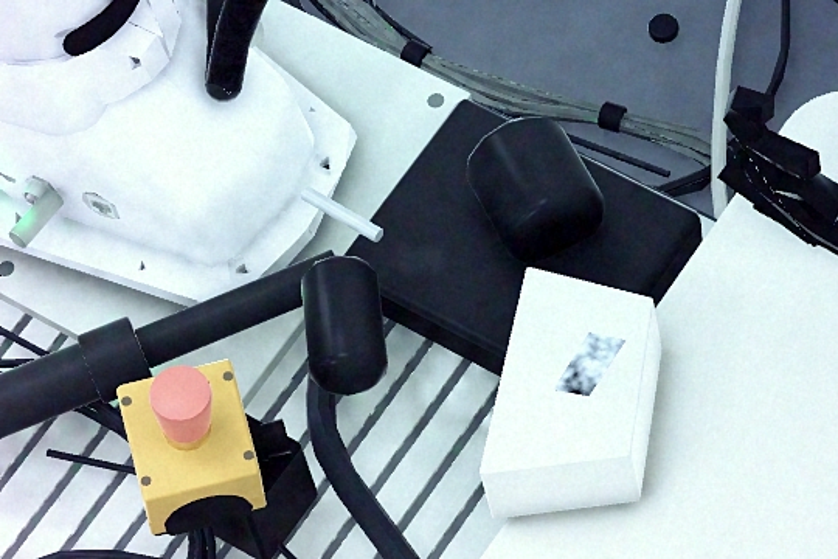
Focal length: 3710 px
Determine the physical width of the white box.
Answer:
0.08 m
If you measured the white box with a tape, what would you get along its longest side?
Answer:
0.12 m
